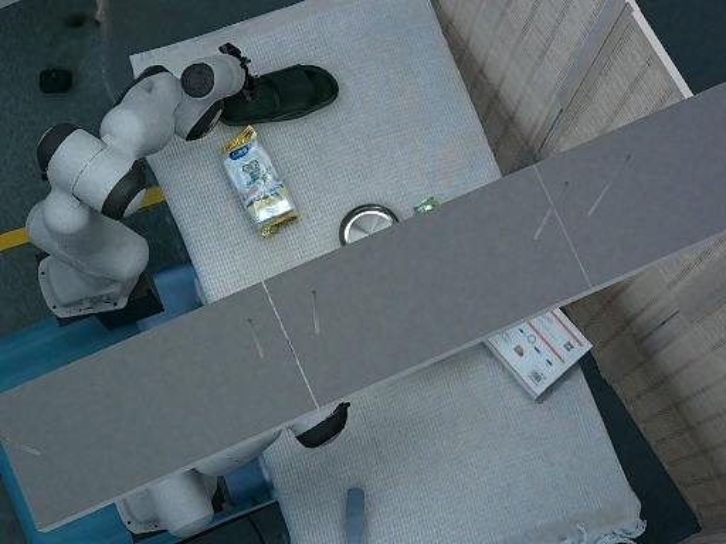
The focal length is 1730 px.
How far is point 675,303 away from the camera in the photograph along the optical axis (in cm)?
356.8

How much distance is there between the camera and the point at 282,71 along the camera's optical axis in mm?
3857

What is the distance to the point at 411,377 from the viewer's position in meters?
3.79

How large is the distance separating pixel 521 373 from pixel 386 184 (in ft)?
1.70

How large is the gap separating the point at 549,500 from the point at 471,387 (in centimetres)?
29.7

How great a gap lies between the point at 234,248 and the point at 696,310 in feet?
3.38

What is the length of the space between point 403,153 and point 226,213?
1.369 feet

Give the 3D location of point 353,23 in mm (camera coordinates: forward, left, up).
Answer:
(3930, 21, 564)

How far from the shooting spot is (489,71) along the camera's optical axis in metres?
3.92

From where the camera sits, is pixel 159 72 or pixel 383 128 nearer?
pixel 159 72

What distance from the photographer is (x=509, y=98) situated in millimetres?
3901

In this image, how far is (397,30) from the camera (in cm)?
392.8

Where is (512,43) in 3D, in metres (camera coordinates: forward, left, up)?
(3.642, -0.314, 0.481)

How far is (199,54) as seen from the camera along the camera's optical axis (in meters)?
3.91

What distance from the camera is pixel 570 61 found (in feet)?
11.05

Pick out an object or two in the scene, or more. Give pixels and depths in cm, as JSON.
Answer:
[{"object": "grey brush", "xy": [358, 506], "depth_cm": 371.2}]

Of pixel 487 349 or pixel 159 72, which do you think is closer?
pixel 159 72

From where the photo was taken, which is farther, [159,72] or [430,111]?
[430,111]
